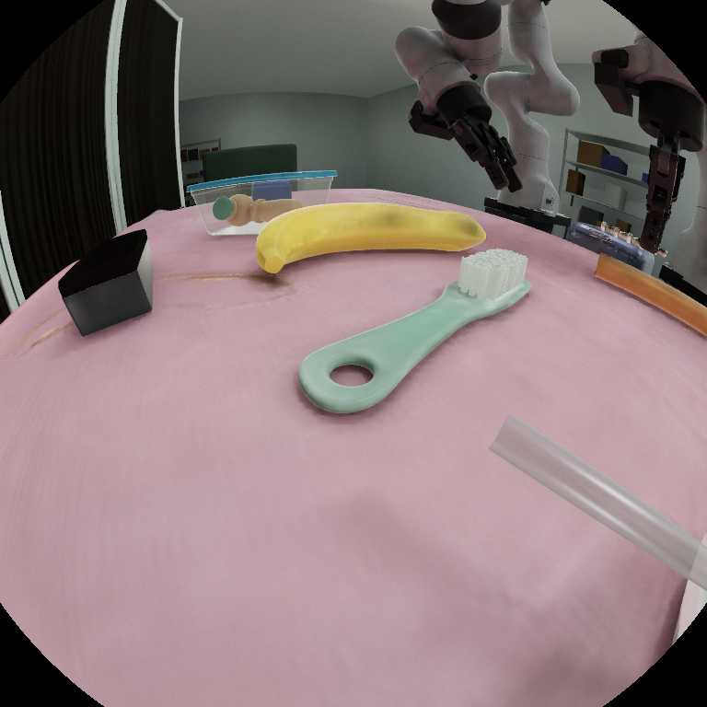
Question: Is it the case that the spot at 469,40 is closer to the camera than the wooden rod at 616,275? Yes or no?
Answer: No

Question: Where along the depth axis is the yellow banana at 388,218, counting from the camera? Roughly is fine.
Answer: 20 cm

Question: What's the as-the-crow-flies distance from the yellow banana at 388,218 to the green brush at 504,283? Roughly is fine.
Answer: 10 cm

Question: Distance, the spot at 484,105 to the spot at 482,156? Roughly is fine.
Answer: 10 cm

